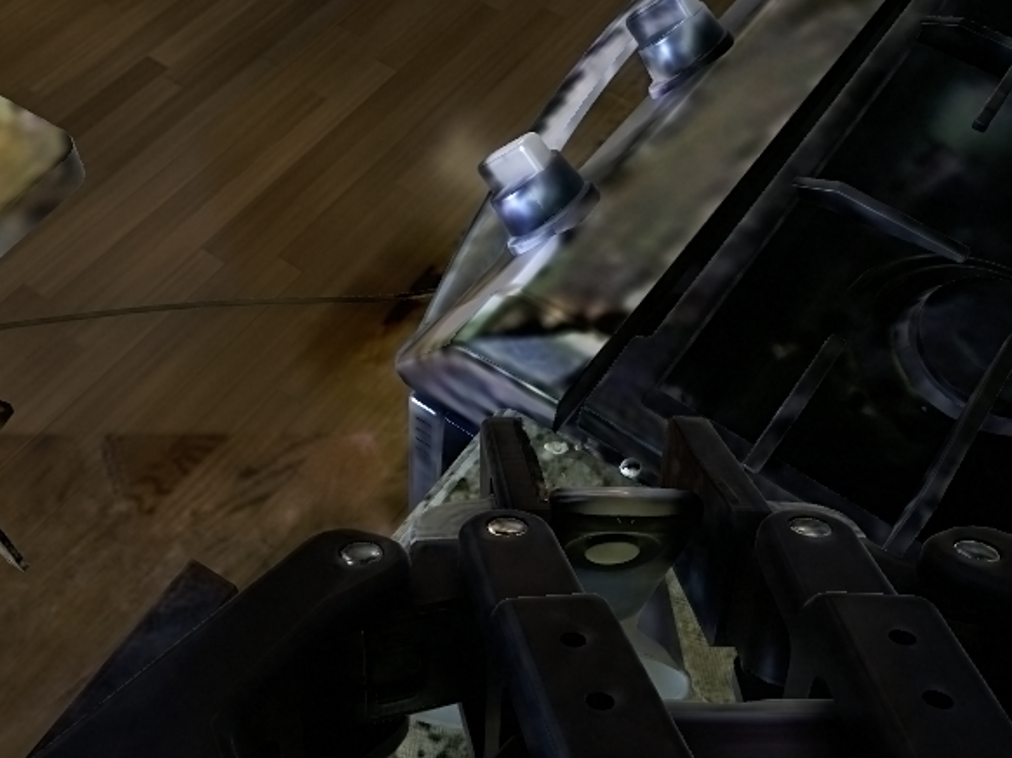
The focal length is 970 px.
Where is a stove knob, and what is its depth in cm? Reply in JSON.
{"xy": [527, 192], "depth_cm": 43.7}
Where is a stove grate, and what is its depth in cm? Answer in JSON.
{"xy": [632, 423], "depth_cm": 38.2}
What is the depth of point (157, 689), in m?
0.091
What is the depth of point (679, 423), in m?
0.158
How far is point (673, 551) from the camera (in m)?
0.151
